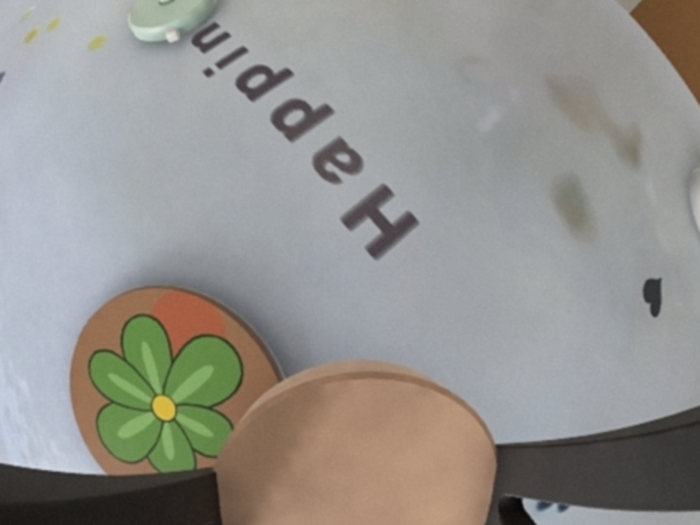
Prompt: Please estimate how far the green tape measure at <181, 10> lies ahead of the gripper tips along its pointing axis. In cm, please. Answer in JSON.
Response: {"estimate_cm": 4.1}

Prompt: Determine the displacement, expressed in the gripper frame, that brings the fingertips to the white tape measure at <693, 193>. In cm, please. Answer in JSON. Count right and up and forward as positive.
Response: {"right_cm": 24.6, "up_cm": 10.1, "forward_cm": 4.8}

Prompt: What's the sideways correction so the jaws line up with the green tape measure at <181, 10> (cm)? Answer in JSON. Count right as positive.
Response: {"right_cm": -7.9}

